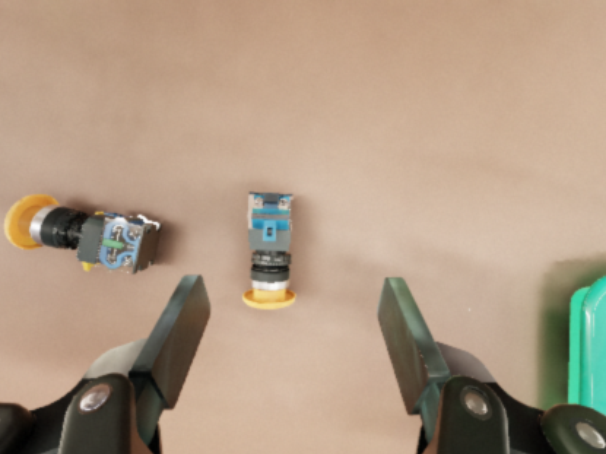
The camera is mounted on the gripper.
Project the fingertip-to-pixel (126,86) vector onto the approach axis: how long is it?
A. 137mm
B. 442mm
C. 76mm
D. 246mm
A. 137mm
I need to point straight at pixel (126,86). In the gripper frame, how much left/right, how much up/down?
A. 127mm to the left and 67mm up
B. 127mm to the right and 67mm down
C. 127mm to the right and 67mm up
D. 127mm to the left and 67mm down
A. 127mm to the left and 67mm up
